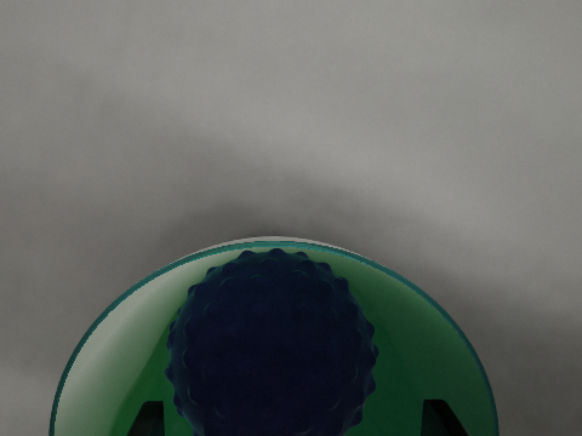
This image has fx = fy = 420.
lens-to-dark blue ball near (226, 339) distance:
13.9 centimetres
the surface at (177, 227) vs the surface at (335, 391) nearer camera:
the surface at (335, 391)
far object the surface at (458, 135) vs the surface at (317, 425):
the surface at (458, 135)
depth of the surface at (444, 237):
21.9 centimetres
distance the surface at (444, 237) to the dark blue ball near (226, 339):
13.2 centimetres
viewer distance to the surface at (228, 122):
20.3 centimetres
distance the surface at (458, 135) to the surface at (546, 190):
5.3 centimetres
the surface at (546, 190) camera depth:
21.8 centimetres
